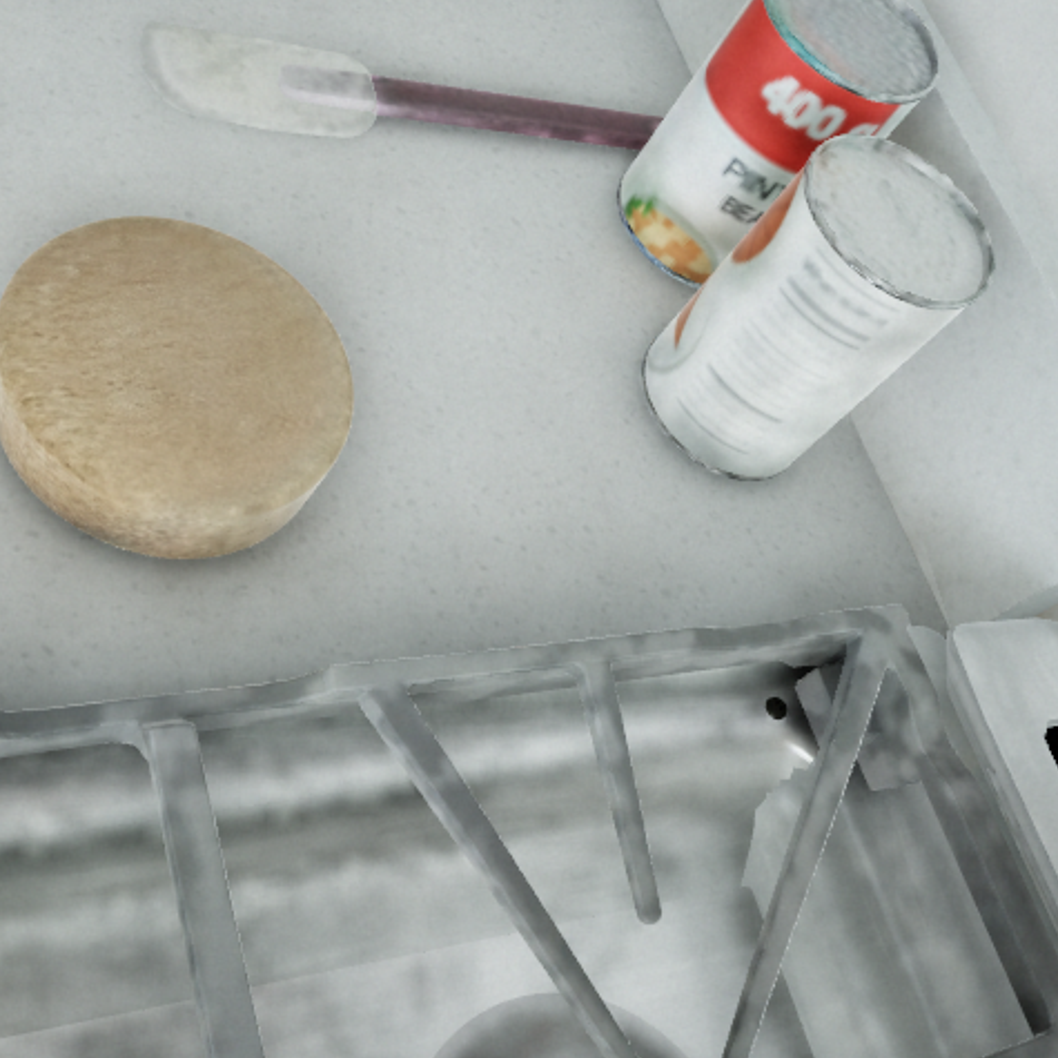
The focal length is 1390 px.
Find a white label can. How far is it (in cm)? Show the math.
Position in the image: (838, 248)
Opposite edges: (675, 446), (945, 176)
Span in the image = sqrt((945 - 675)^2 + (446 - 176)^2) = 382 px
Physical span: about 13.2 cm
Depth = focal length * physical span / span in the image = 1390 * 13.2 / 382 = 48.0 cm
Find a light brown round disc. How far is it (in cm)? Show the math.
Position in the image: (181, 444)
Opposite edges: (0, 305), (329, 469)
Span in the image = sqrt((329 - 0)^2 + (469 - 305)^2) = 368 px
Physical span: about 11.1 cm
Depth = focal length * physical span / span in the image = 1390 * 11.1 / 368 = 41.9 cm
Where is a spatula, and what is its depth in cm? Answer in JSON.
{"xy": [290, 81], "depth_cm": 54.7}
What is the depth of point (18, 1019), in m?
0.38
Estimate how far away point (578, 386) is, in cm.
53.2
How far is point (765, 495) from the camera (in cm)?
53.8
